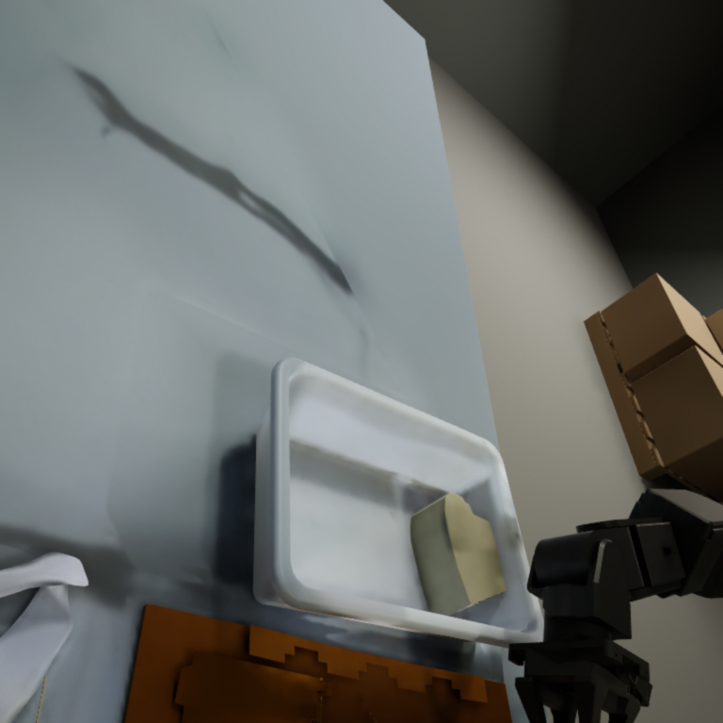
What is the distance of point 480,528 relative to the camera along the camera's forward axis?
72.3 centimetres

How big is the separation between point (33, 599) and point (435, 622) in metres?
0.322

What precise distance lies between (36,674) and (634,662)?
1.486 ft

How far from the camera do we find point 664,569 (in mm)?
669

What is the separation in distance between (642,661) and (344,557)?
28.1cm

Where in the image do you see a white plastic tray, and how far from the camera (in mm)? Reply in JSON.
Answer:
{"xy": [322, 462], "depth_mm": 700}

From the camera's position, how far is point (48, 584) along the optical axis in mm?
431

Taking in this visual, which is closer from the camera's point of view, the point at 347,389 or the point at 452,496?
the point at 347,389

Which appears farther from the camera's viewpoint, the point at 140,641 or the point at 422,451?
the point at 422,451

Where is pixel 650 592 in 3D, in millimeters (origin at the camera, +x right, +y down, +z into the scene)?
(293, 234, 643)

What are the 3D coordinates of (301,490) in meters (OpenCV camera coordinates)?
(-0.062, 0.133, 0.658)

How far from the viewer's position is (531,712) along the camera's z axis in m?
0.533

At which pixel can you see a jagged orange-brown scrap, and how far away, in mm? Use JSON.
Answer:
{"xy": [466, 685], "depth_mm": 641}

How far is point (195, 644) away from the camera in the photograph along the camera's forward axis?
0.489 m

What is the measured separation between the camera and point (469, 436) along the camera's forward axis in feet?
2.506

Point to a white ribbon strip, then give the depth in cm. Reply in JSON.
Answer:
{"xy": [37, 640], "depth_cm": 42.7}

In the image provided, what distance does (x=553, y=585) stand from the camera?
0.575 meters

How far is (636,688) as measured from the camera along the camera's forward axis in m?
0.580

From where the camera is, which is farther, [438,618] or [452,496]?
[452,496]

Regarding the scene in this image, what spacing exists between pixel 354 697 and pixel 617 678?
22.0 cm
